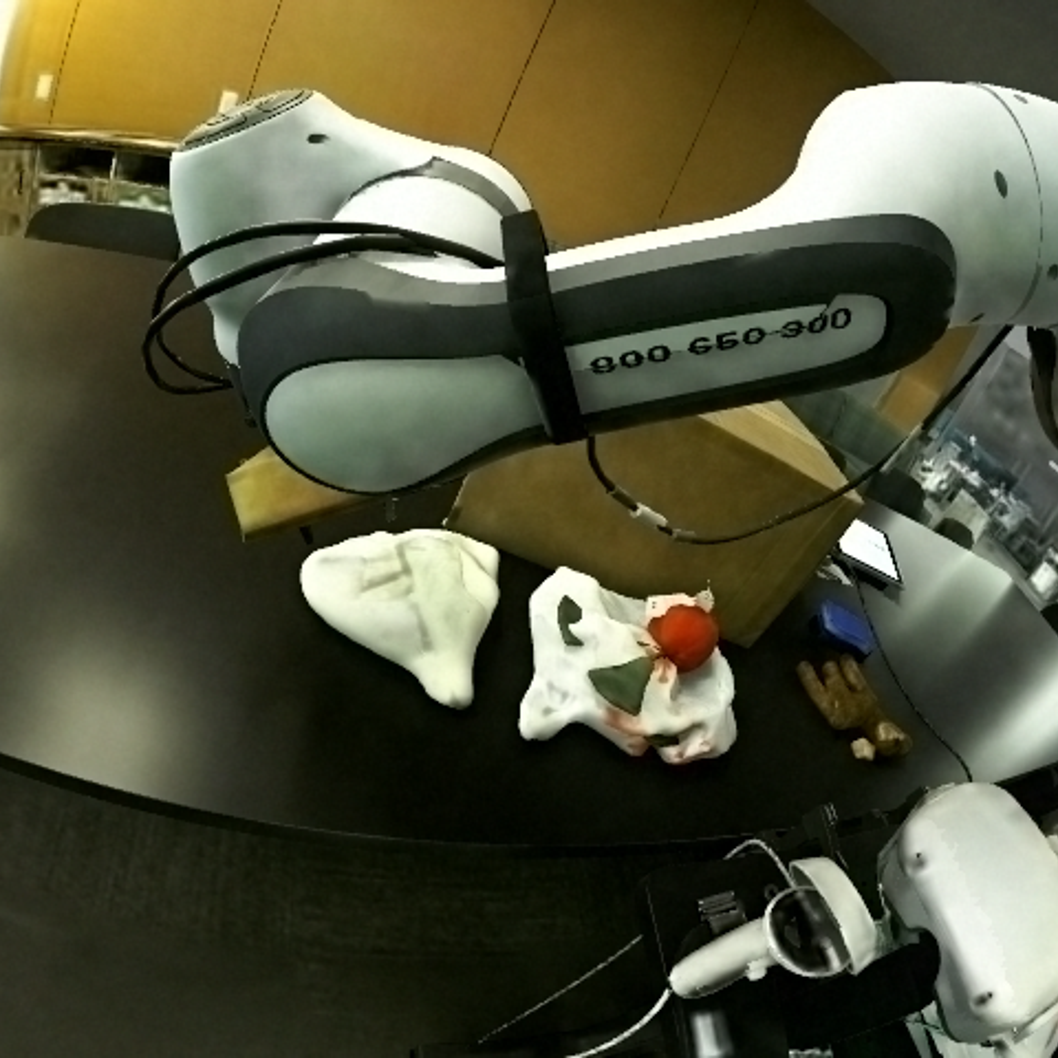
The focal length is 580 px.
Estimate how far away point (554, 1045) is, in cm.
73.3
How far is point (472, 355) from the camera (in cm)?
16.1
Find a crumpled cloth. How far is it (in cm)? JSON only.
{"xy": [426, 589], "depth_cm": 51.8}
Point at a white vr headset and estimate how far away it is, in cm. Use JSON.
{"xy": [953, 887], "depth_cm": 19.5}
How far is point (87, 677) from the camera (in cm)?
38.2
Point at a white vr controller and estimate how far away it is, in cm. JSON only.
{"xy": [752, 946], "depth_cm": 26.2}
